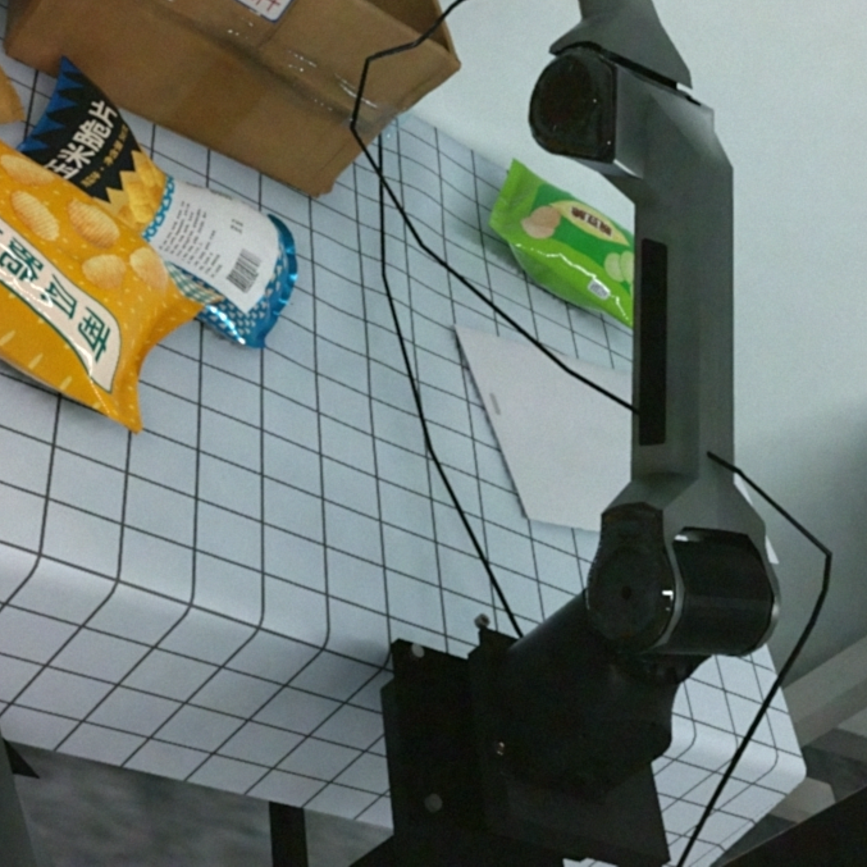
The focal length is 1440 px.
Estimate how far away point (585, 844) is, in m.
0.795
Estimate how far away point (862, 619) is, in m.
2.299
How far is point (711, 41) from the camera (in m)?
1.385
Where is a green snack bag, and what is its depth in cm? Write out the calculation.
Position in the image: (584, 263)
Opposite edges: (545, 288), (594, 207)
Size in pixels = sqrt((594 - 545)^2 + (288 - 207)^2) = 95 px
Physical size ≈ 9.1 cm
Distance from the camera = focal length * physical size / size in pixels = 1440 * 9.1 / 95 = 137.9 cm
